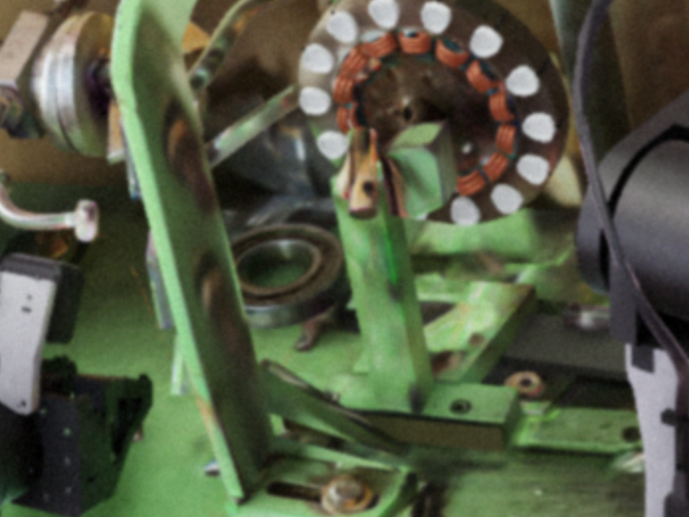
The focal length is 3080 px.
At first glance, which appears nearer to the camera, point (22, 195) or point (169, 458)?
point (169, 458)

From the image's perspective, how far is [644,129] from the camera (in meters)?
1.130

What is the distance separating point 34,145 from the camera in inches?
74.40

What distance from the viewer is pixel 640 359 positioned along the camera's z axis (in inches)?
44.43

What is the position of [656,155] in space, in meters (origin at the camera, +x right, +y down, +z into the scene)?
(0.113, -0.037, 1.113)

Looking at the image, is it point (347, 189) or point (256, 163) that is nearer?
point (347, 189)

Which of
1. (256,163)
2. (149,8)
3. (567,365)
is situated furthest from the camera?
(256,163)

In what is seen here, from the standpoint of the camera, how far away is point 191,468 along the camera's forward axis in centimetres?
166.1

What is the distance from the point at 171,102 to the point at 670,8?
0.327m

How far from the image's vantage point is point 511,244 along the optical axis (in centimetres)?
176.4

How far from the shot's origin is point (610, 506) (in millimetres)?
1579

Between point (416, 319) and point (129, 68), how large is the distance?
0.245 metres

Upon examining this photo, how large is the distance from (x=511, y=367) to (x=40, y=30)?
312mm

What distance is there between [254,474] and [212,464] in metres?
0.049

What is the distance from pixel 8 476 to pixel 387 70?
0.920 feet

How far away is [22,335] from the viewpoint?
1.557m

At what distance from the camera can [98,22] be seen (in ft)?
5.373

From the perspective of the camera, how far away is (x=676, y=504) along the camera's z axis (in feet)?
3.710

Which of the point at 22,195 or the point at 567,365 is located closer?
the point at 567,365

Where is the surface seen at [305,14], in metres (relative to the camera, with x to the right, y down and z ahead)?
(-0.022, -0.140, 1.773)

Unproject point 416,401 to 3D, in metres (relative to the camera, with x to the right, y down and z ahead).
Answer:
(0.038, 0.075, 1.624)

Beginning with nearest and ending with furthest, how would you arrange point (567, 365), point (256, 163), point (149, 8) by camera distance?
point (149, 8) < point (567, 365) < point (256, 163)

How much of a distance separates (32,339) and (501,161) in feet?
0.834
